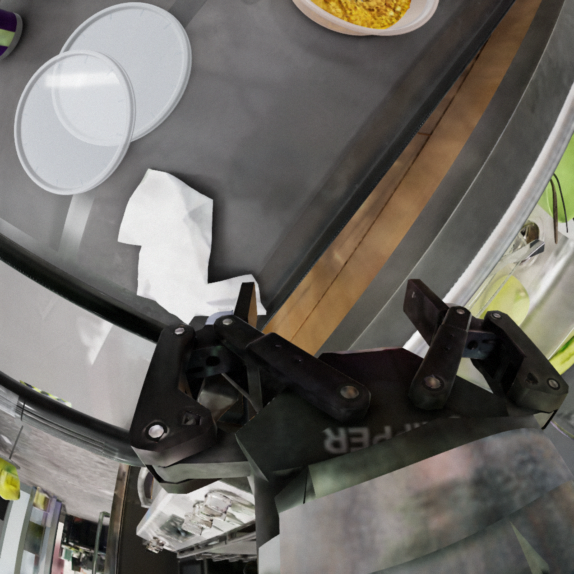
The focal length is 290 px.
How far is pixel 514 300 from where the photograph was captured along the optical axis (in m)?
0.393

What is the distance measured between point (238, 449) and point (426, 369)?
58mm

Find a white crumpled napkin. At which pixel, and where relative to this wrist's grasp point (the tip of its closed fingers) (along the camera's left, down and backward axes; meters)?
(162, 215), offset (0.114, -0.050, -0.019)

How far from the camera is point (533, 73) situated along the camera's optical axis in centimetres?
14.0

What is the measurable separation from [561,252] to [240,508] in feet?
2.473

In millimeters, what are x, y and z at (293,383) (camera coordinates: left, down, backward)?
(-2, 27, -78)

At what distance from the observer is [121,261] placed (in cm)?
23.2

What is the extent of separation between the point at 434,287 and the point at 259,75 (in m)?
0.232

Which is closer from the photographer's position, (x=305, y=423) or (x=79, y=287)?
(x=305, y=423)

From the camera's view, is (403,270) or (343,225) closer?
(343,225)

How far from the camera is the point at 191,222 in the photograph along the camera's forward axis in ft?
0.649

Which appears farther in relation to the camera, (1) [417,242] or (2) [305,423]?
(1) [417,242]

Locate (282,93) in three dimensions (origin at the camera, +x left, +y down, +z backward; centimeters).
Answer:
(0.3, -14.2, -18.1)

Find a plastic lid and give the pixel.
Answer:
(51, 133)

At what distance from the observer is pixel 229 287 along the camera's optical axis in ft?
0.792

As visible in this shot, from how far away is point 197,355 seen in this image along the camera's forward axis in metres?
0.105

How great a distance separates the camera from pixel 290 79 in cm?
17.5

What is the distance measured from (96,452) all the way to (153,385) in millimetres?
229

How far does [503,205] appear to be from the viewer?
0.683 ft
